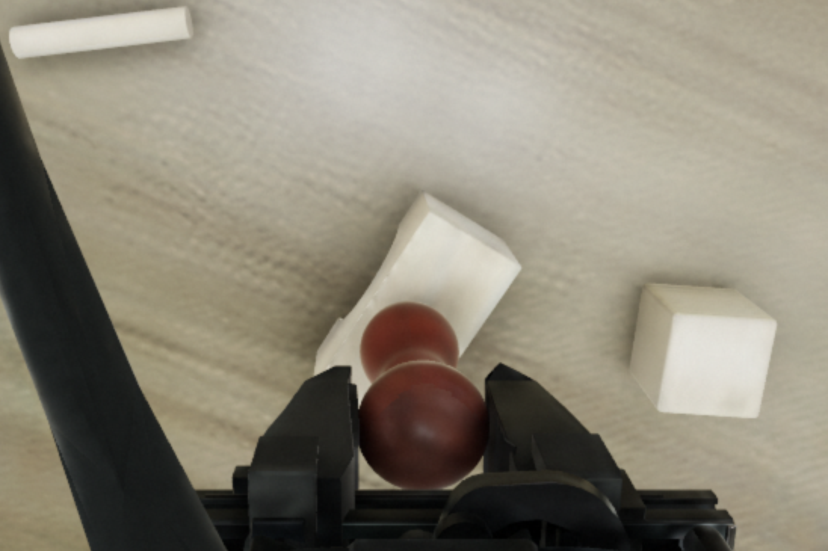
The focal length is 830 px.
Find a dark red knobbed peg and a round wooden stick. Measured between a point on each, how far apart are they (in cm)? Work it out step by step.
Dark red knobbed peg: pixel (428, 415), depth ≈ 16.2 cm
Round wooden stick: pixel (166, 21), depth ≈ 22.4 cm
Difference across the image ≈ 11.4 cm
Depth difference = 22.4 - 16.2 = 6.2 cm
Straight-line distance = √(difference across the image² + depth difference²) = √(11.4² + 6.2²) = 13.0 cm
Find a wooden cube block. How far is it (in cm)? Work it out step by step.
Location: (726, 350)
Edge pixels: (633, 346), (770, 355)
Size in the image = √((770 - 633)² + (355 - 346)²) = 137 px
Actual size ≈ 3.9 cm
Depth = focal length · actual size / size in the image = 830 · 3.9 / 137 = 23.6 cm
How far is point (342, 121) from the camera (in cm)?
23.9
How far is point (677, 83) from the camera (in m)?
0.24
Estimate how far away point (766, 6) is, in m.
0.23
